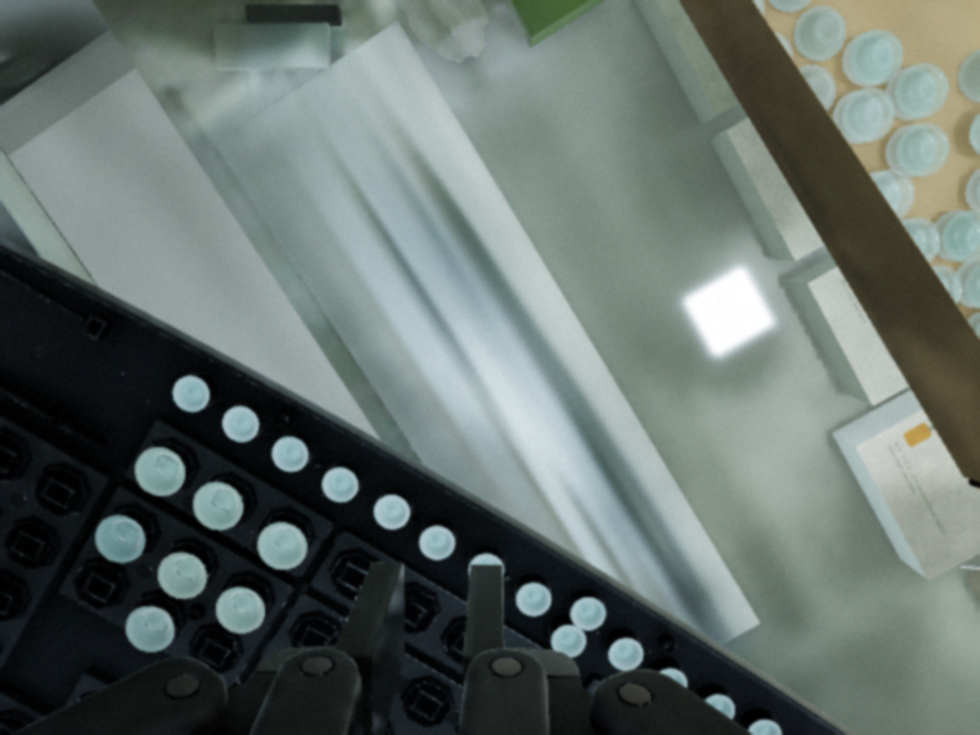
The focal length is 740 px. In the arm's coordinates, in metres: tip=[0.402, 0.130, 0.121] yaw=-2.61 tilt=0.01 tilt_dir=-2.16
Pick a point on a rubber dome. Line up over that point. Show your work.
Rubber dome: pixel (810, 31)
Going straight down, the gripper lands at: (453, 516)
Gap right in the image ≈ 0.089 m
Gap up in the image ≈ 0.132 m
Image right, in the arm's axes = (cos(yaw), sin(yaw)) = (cos(-2.61), sin(-2.61)) = (-0.862, -0.507)
Image up, in the arm's axes = (-sin(yaw), cos(yaw)) = (0.507, -0.862)
Move = gap right × image right + gap up × image up = 0.089 × (-0.862, -0.507) + 0.132 × (0.507, -0.862) = (-0.010, -0.159) m
Target = tip + move = (0.402, 0.130) + (-0.010, -0.159) = (0.392, -0.029) m
Length of the move = √((-0.010)² + (-0.159)²) = 0.159 m
Lined up already (within 0.02 m)? 0.159 ≥ 0.02, so no
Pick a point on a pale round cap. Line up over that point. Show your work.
Pale round cap: pixel (213, 506)
Going straight down, the gripper lands at: (453, 516)
Gap right in the image ≈ -0.067 m
Gap up in the image ≈ 0.003 m
Image right, in the arm's axes = (cos(yaw), sin(yaw)) = (cos(-2.61), sin(-2.61)) = (-0.862, -0.507)
Image up, in the arm's axes = (-sin(yaw), cos(yaw)) = (0.507, -0.862)
Move = gap right × image right + gap up × image up = -0.067 × (-0.862, -0.507) + 0.003 × (0.507, -0.862) = (0.059, 0.031) m
Target = tip + move = (0.402, 0.130) + (0.059, 0.031) = (0.461, 0.161) m
Length of the move = √(0.059² + 0.031²) = 0.067 m
Lined up already (within 0.02 m)? 0.067 ≥ 0.02, so no
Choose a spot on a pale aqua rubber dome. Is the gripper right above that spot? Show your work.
Pale aqua rubber dome: pixel (121, 545)
Going straight down, the gripper lands at: (453, 516)
Gap right in the image ≈ -0.092 m
Gap up in the image ≈ -0.009 m
Image right, in the arm's axes = (cos(yaw), sin(yaw)) = (cos(-2.61), sin(-2.61)) = (-0.862, -0.507)
Image up, in the arm's axes = (-sin(yaw), cos(yaw)) = (0.507, -0.862)
Move = gap right × image right + gap up × image up = -0.092 × (-0.862, -0.507) + (-0.009) × (0.507, -0.862) = (0.075, 0.054) m
Target = tip + move = (0.402, 0.130) + (0.075, 0.054) = (0.477, 0.184) m
Length of the move = √(0.075² + 0.054²) = 0.092 m
Lined up (within 0.02 m)? 0.092 ≥ 0.02, so no
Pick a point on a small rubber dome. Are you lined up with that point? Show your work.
Small rubber dome: pixel (184, 391)
Going straight down, the gripper lands at: (453, 516)
Gap right in the image ≈ -0.073 m
Gap up in the image ≈ 0.035 m
Image right, in the arm's axes = (cos(yaw), sin(yaw)) = (cos(-2.61), sin(-2.61)) = (-0.862, -0.507)
Image up, in the arm's axes = (-sin(yaw), cos(yaw)) = (0.507, -0.862)
Move = gap right × image right + gap up × image up = -0.073 × (-0.862, -0.507) + 0.035 × (0.507, -0.862) = (0.081, 0.007) m
Target = tip + move = (0.402, 0.130) + (0.081, 0.007) = (0.483, 0.137) m
Length of the move = √(0.081² + 0.007²) = 0.081 m
Lined up (within 0.02 m)? 0.081 ≥ 0.02, so no
